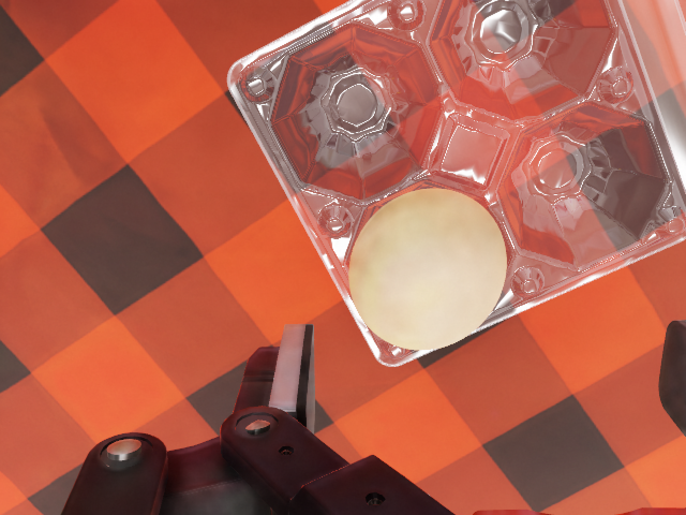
Operator: How far is the egg at (438, 273) from me, looking through this camera (centimeters)? Number only.
Robot: 18.0
Operator: distance from point (4, 381) to the egg at (438, 273) (centimeters)? Number only.
Robot: 17.8
Operator: Which has the lower depth value, point (98, 363) or point (309, 16)?
Robot: point (309, 16)
